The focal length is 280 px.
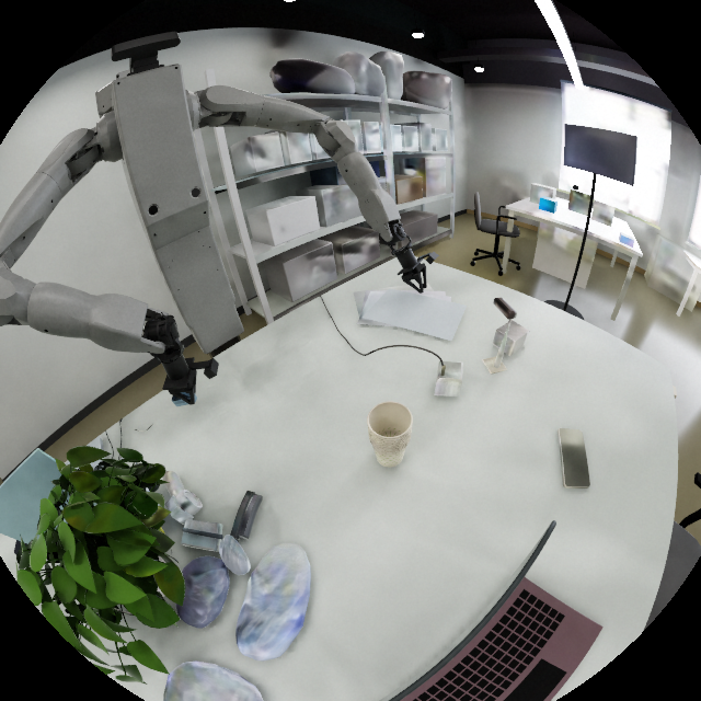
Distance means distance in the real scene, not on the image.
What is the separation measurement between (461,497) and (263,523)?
37.5 centimetres

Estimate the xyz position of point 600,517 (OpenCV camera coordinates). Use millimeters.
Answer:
(500, 333, 325)

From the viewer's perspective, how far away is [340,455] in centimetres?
54.8

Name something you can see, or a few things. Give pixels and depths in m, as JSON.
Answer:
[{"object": "green potted plant", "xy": [133, 576], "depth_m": 0.229}, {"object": "cream cup", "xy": [392, 435], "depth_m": 0.513}, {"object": "maroon laptop", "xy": [520, 606], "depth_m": 0.250}]

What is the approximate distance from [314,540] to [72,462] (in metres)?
0.442

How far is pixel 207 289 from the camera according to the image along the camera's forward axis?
76.8 cm

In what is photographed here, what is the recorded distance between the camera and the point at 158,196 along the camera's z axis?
0.498 m

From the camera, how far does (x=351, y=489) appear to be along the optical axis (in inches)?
19.23

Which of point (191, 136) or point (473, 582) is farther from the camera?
point (191, 136)

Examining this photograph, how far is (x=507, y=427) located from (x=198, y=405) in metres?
0.783

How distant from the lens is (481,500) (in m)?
0.431

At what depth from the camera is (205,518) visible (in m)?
0.446

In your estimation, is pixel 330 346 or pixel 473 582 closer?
pixel 473 582

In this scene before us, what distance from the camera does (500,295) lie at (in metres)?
0.942

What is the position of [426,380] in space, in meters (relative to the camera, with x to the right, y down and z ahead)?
(0.189, 0.075, 0.676)

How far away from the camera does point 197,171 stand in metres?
0.536

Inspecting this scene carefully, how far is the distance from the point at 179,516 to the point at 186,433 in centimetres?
24.7

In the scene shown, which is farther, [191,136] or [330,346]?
[330,346]
